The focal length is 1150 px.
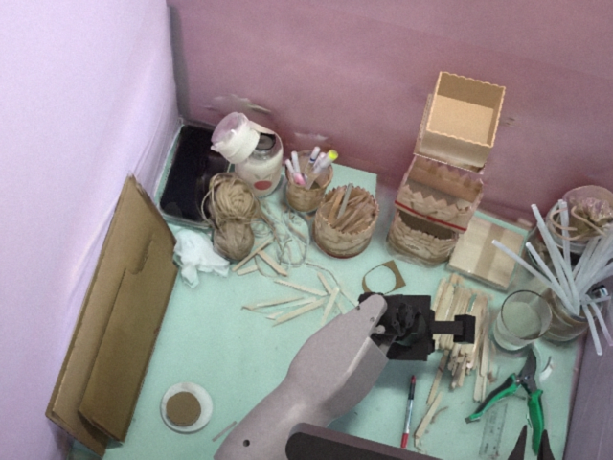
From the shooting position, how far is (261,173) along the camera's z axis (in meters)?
1.908

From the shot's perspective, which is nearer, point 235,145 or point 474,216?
point 235,145

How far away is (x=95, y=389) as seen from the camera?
1716mm

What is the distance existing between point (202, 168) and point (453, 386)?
0.562 m

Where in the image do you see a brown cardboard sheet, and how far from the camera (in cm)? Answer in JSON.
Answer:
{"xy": [135, 350], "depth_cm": 182.7}

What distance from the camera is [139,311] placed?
1820 mm

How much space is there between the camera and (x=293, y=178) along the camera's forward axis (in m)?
1.891

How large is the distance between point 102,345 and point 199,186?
0.371 metres

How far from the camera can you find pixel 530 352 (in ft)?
6.303

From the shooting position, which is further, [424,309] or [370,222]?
[370,222]

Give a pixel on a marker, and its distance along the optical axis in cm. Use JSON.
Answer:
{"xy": [408, 412], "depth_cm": 187.4}

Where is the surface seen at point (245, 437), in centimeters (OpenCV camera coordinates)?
(-8.5, 29.1, 161.5)

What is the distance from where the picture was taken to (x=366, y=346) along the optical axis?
5.318 feet

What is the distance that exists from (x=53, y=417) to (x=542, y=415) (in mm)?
790

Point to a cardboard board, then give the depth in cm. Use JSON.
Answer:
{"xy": [82, 354], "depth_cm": 165.5}

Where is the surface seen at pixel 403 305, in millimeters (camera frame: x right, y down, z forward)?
(140, 108, 1662)

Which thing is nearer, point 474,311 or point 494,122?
point 494,122

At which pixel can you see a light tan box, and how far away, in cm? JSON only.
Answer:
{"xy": [452, 136], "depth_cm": 160.6}

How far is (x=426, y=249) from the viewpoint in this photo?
1.926 meters

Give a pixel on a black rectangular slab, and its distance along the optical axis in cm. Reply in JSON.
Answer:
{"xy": [190, 158], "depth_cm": 198.2}

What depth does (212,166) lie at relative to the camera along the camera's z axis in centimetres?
198.0

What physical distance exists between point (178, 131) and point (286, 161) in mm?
221
